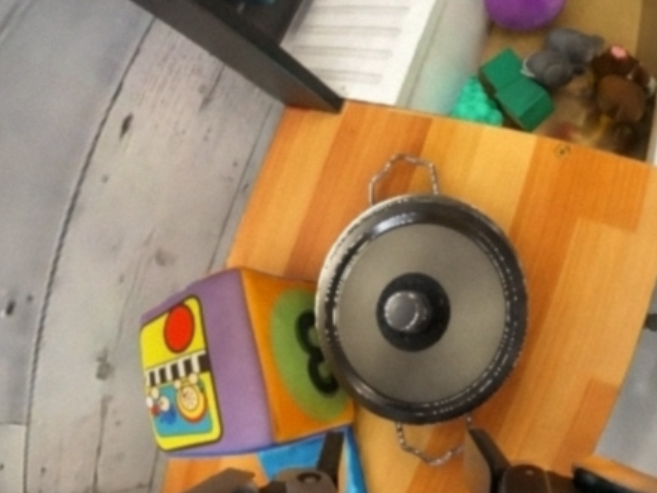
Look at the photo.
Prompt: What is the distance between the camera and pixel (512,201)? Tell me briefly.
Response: I'd estimate 20.1 cm.

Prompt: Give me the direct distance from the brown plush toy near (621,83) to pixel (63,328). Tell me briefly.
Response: The distance is about 35.7 cm.

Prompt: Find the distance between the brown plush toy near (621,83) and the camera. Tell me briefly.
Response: 21.1 cm.

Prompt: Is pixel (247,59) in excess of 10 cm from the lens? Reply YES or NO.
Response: YES

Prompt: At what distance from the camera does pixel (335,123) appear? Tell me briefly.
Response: That's 26.8 cm.

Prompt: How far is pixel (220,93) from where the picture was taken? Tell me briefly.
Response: Around 24.9 cm.

